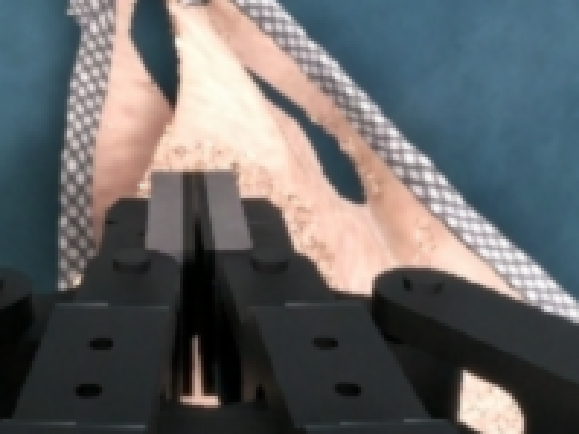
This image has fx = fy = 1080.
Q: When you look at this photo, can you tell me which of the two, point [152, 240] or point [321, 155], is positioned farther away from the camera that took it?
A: point [321, 155]
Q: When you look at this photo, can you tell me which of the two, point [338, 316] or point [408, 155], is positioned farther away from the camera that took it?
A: point [408, 155]
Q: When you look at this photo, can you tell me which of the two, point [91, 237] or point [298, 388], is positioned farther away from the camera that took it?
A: point [91, 237]
